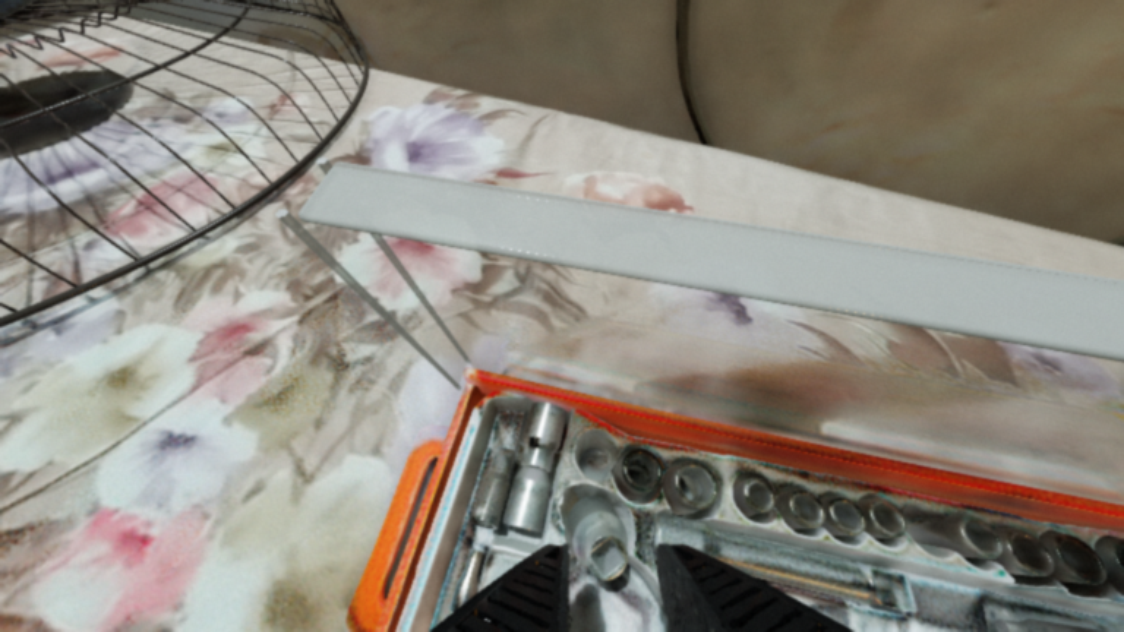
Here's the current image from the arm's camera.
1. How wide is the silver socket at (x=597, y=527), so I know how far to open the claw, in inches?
about 0.7 inches
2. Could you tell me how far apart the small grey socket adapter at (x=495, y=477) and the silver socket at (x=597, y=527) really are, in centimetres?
about 3.6 centimetres
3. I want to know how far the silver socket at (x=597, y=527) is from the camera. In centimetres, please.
about 10.2 centimetres
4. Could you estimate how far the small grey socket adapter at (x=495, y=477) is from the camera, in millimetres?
about 113 millimetres
